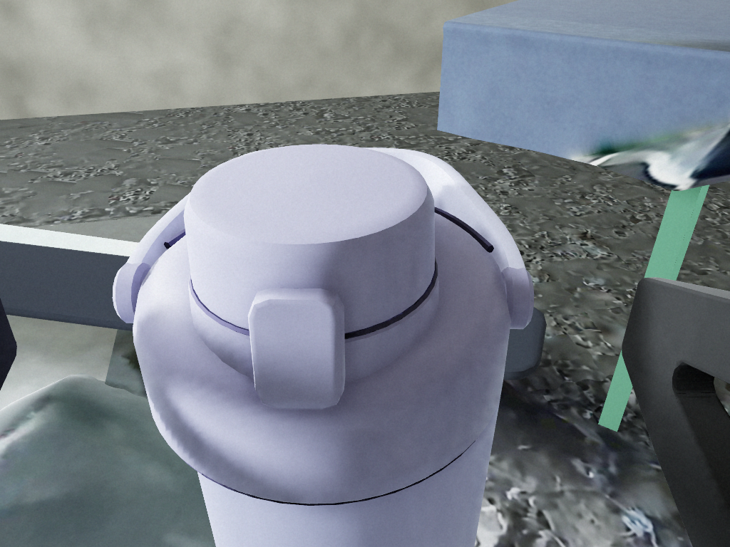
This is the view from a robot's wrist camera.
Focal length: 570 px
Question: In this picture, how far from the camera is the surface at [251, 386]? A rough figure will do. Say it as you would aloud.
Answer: three inches

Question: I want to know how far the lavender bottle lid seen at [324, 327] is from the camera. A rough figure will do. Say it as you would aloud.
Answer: three inches

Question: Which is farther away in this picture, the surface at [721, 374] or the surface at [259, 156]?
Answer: the surface at [259, 156]

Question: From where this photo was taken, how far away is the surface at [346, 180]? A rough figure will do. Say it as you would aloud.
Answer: three inches

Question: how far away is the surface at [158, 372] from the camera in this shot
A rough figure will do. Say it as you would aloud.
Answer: three inches

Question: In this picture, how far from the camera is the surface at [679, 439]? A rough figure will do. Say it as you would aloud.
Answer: three inches

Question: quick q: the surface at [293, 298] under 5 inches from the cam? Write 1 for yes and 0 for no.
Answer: 1

